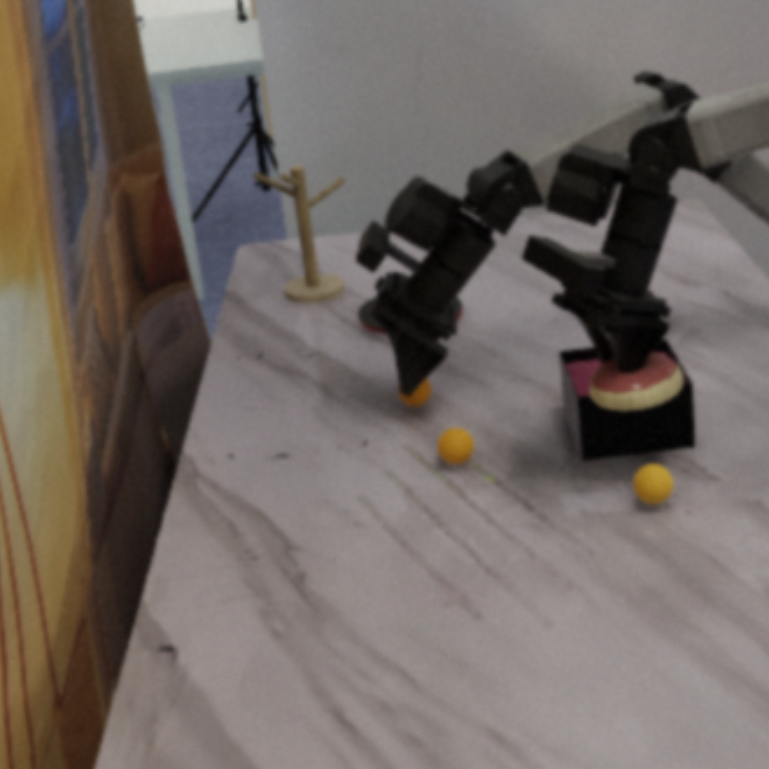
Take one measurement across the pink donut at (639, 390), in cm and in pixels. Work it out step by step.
Physical size: about 9.5 cm
Opposite edges: (590, 388), (682, 377)
Size in the image = sqrt((682 - 590)^2 + (388 - 377)^2) = 93 px
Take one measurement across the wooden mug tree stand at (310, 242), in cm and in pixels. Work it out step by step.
Physical size: about 20.5 cm
Opposite edges: (296, 165), (321, 302)
Size in the image = sqrt((321 - 296)^2 + (302 - 165)^2) = 139 px
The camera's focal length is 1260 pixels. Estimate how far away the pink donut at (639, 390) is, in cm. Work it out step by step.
Distance = focal length * physical size / size in the image = 1260 * 9.5 / 93 = 128.7 cm
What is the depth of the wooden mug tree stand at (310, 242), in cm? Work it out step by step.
Distance = focal length * physical size / size in the image = 1260 * 20.5 / 139 = 185.8 cm
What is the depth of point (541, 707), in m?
1.00
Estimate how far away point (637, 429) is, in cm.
136.5
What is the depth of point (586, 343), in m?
1.66
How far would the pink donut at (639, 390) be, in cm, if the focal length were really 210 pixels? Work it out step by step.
Distance = focal length * physical size / size in the image = 210 * 9.5 / 93 = 21.5 cm
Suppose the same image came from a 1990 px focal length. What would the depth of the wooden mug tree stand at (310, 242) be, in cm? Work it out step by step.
Distance = focal length * physical size / size in the image = 1990 * 20.5 / 139 = 293.5 cm
